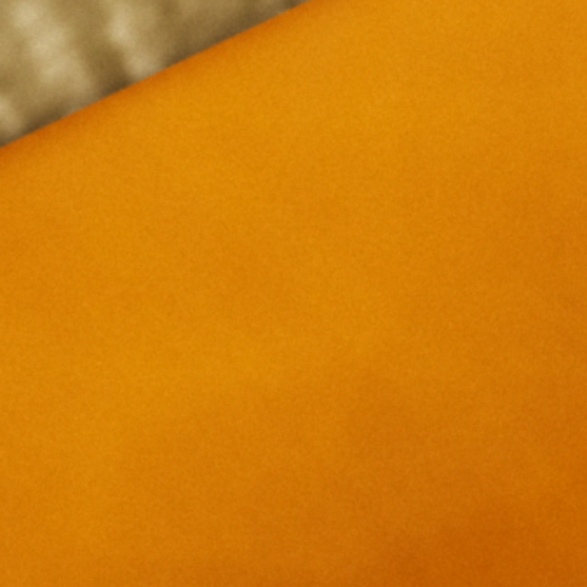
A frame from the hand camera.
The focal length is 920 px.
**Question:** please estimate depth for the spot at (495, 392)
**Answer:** 5.1 in.

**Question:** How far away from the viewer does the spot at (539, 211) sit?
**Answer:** 5.9 in.

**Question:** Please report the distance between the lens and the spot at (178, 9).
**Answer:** 6.3 in.

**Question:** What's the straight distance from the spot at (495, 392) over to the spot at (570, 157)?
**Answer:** 2.0 in.

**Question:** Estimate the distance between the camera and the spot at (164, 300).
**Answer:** 5.4 in.

